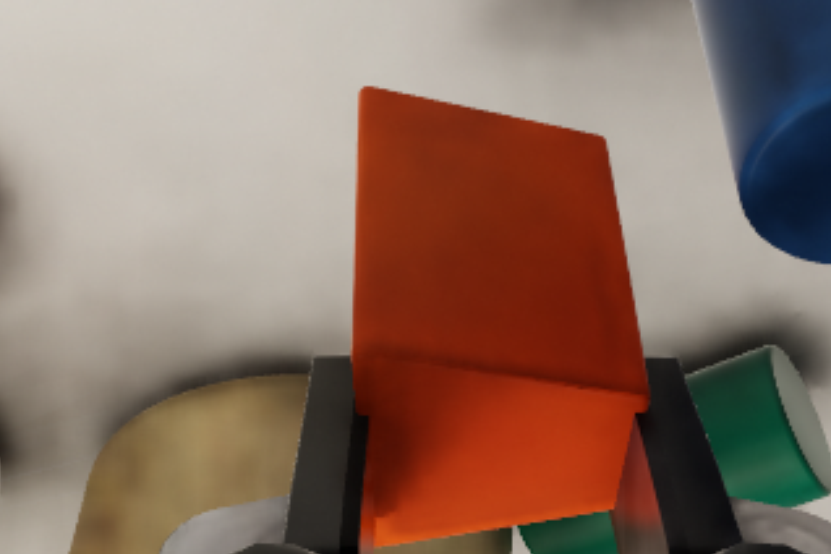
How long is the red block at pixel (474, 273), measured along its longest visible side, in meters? 0.051 m
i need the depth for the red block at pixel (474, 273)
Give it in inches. 5.5 in
